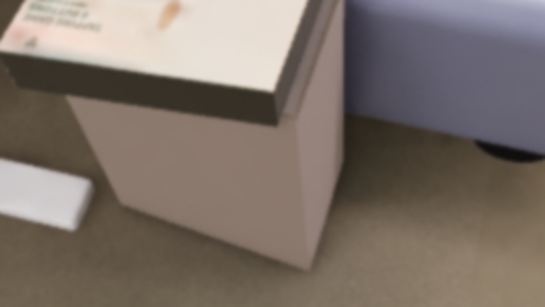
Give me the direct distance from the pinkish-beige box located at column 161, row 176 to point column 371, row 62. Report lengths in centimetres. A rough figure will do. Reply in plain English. distance from the pinkish-beige box located at column 161, row 176 to point column 371, row 62 is roughly 29 cm
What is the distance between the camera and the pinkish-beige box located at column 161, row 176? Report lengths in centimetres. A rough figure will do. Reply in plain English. The depth at the pinkish-beige box located at column 161, row 176 is 102 cm.
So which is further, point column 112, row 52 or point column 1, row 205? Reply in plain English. Comparing how far point column 112, row 52 and point column 1, row 205 are from the camera, the farther is point column 1, row 205.
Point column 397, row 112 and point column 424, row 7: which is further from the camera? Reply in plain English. From the camera's viewpoint, the farther of point column 397, row 112 and point column 424, row 7 is point column 397, row 112.
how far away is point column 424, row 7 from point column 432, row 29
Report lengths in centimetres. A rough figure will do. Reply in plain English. The 3D distance between point column 432, row 29 and point column 424, row 7 comes to 3 cm.
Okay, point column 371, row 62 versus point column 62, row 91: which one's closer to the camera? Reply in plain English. In this photo, of point column 371, row 62 and point column 62, row 91, the one closer to the camera is point column 62, row 91.
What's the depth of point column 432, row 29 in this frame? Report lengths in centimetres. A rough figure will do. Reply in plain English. The camera's distance to point column 432, row 29 comes out to 87 cm.
